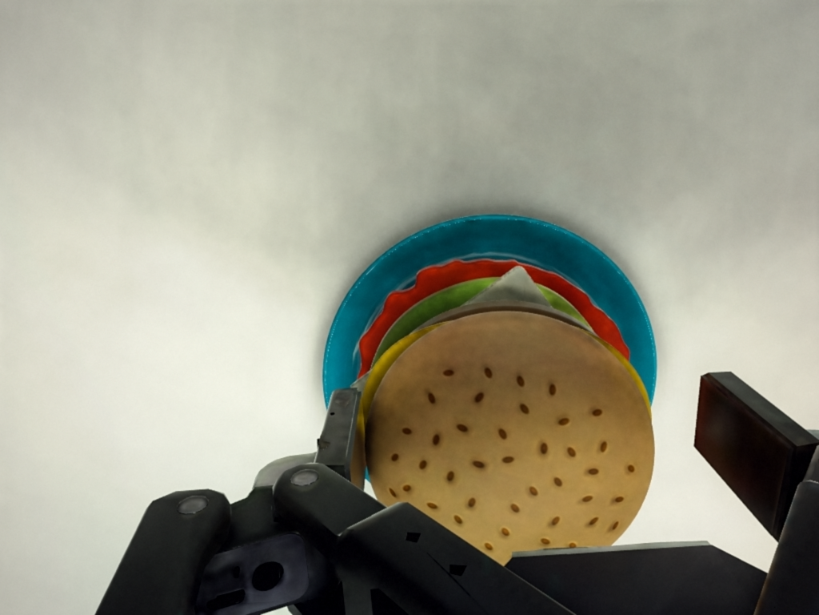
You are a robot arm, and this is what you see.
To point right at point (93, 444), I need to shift 5.2 inches to the left and 1.3 inches down.
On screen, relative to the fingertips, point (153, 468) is lower.
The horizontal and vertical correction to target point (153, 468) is 4.5 inches to the left and 1.6 inches down.
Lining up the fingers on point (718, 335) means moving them 2.6 inches to the right and 0.2 inches up.
